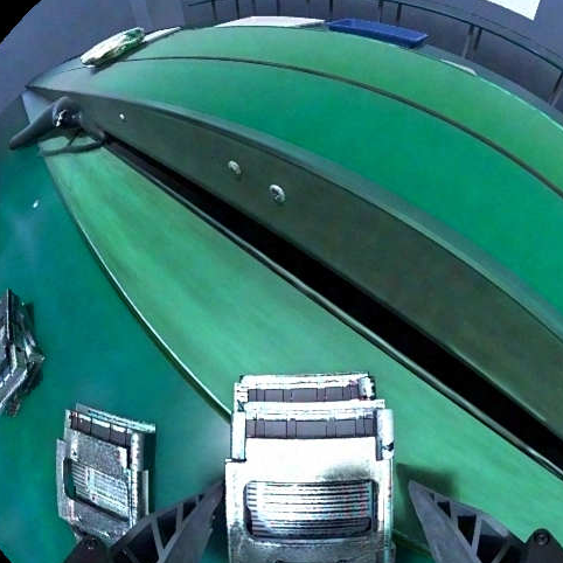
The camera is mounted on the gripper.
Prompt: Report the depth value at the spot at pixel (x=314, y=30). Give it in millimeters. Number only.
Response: 249

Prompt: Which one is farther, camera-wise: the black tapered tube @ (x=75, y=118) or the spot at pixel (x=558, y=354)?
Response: black tapered tube @ (x=75, y=118)

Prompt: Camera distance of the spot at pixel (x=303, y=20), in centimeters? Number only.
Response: 60.4

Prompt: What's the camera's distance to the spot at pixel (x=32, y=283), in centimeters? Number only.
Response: 21.4

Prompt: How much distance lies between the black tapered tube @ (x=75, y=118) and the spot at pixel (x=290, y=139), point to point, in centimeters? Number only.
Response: 44.5

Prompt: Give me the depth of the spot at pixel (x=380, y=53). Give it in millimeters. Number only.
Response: 191

